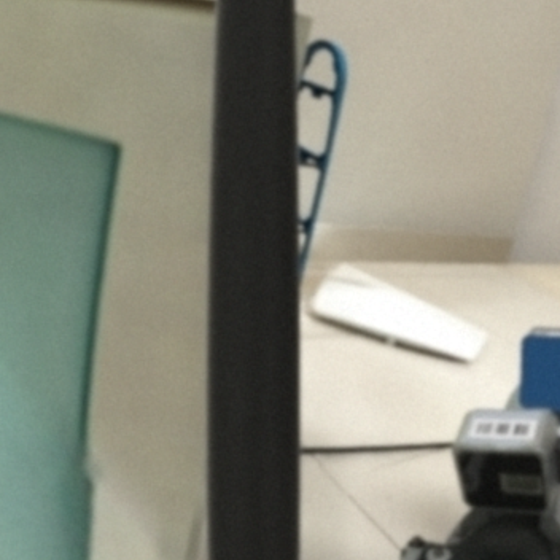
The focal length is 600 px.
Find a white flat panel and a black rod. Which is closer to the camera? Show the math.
White flat panel: pixel (361, 301), depth ≈ 141.0 cm
Black rod: pixel (239, 231), depth ≈ 6.3 cm
Depths: 6.3 < 141.0
Answer: black rod
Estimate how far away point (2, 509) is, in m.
0.25
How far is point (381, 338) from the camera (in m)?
1.24
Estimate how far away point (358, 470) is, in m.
0.80
